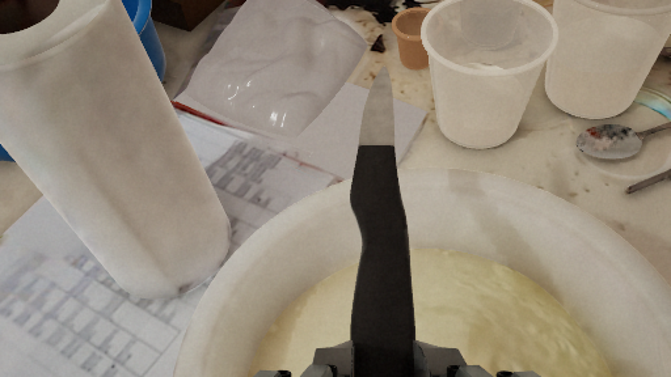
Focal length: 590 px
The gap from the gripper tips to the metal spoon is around 39.5 centimetres.
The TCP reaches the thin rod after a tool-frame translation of 22.5 centimetres to the right, 5.7 centimetres up and 27.2 centimetres forward.
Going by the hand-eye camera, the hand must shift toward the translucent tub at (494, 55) up.
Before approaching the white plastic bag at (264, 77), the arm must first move 10.2 centimetres to the left and 16.1 centimetres up.
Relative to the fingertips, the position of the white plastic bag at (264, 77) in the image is higher.
